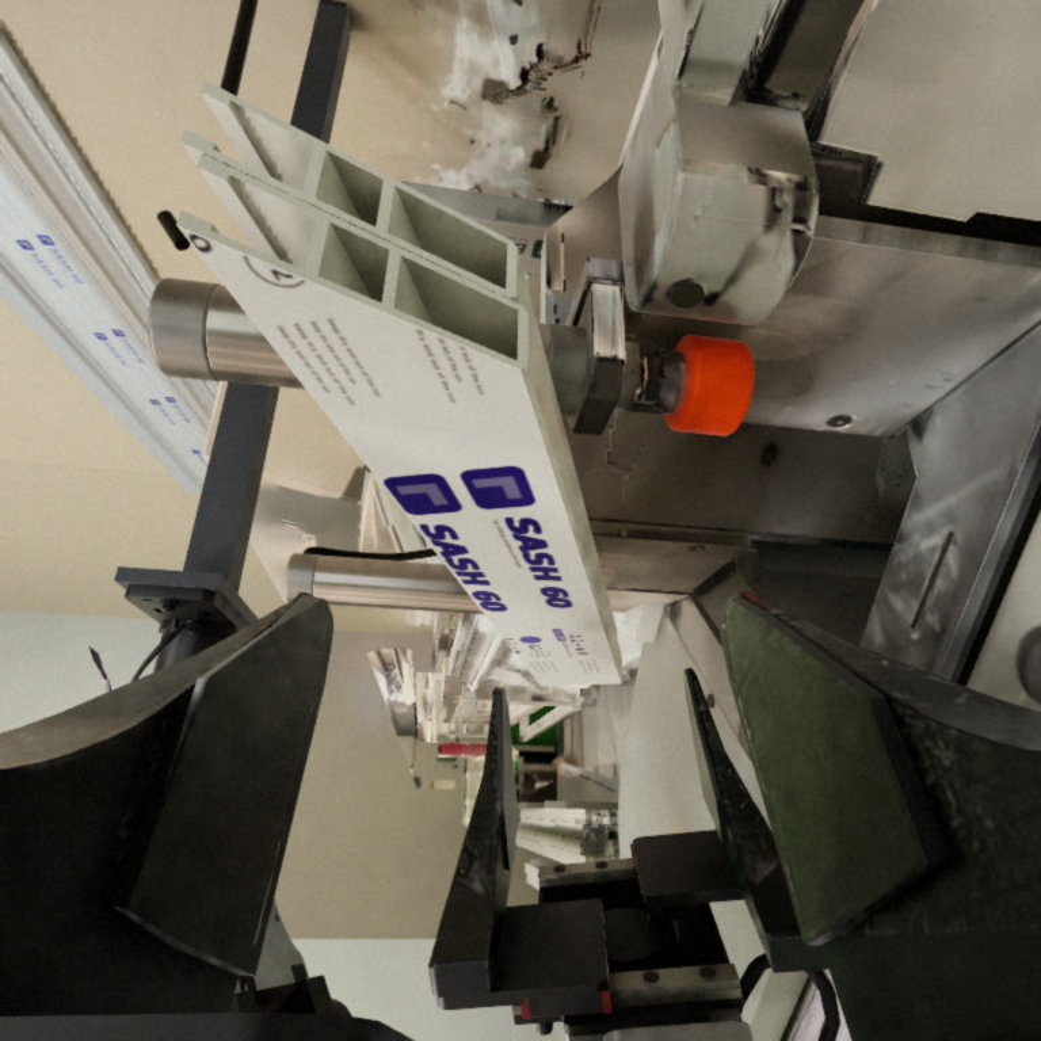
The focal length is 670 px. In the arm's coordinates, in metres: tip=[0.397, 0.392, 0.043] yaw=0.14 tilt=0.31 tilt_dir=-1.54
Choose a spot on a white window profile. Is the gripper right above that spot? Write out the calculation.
White window profile: pixel (396, 353)
Spot straight below the gripper: (528, 375)
Error right in the picture: about -0.031 m
Error up in the picture: about 0.008 m
Picture right, in the arm's axes = (cos(yaw), sin(yaw)) = (cos(0.14), sin(0.14)) = (0.990, 0.140)
Picture up, in the arm's axes = (-sin(yaw), cos(yaw)) = (-0.140, 0.990)
Move = error right * picture right + error up * picture up = -0.031 * (0.990, 0.140) + 0.008 * (-0.140, 0.990) = (-0.032, 0.004) m
Goal = tip + move = (0.397, 0.392) + (-0.032, 0.004) = (0.365, 0.396) m
Length of the move = sqrt((-0.032)^2 + 0.004^2) = 0.032 m
Lined up (within 0.02 m)? 0.032 >= 0.02, so no
